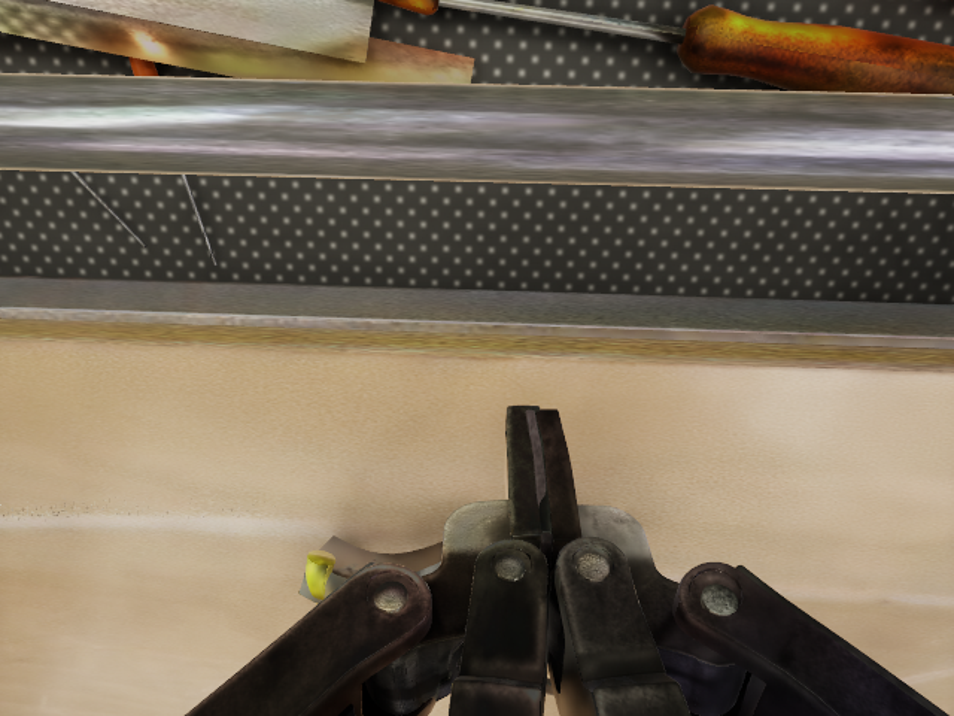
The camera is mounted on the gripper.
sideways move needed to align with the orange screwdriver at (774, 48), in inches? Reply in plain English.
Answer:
Measured sideways from the fingers, the position of the orange screwdriver at (774, 48) is 3.7 inches to the right.
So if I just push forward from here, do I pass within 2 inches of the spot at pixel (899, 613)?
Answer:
No
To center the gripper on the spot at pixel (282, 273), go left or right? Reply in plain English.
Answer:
Aligning the TCP with the spot at pixel (282, 273) requires a shift to the left.
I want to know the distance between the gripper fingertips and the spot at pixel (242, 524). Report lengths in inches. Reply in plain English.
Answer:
Measured from the fingertips, the spot at pixel (242, 524) is 3.9 inches away.
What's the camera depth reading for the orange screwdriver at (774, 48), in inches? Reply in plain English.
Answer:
The orange screwdriver at (774, 48) lies at roughly 9.4 inches from the camera.
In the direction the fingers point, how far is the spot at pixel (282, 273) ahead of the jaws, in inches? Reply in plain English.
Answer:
In the pointing direction, the distance still to close between the jaws and the spot at pixel (282, 273) is 6.0 inches.
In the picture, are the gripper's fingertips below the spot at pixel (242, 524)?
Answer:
No.
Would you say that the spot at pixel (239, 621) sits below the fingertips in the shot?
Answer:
Yes.
